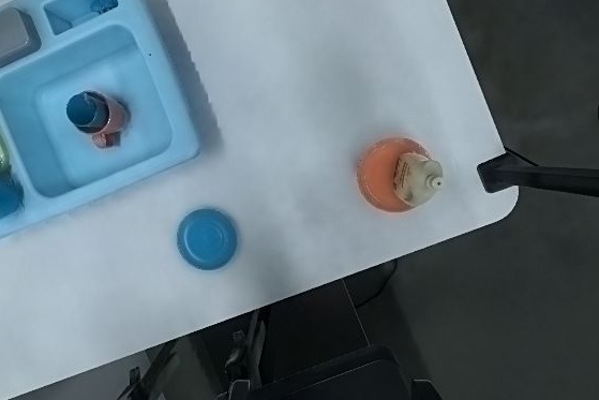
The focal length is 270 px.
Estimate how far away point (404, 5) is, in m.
0.392
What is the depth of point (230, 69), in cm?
41.4
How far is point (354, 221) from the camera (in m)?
0.414
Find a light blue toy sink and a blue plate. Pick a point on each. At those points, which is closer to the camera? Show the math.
Light blue toy sink: pixel (32, 80), depth ≈ 36.8 cm
Blue plate: pixel (209, 249), depth ≈ 42.7 cm
Compare the depths: 36.8 < 42.7
Answer: light blue toy sink
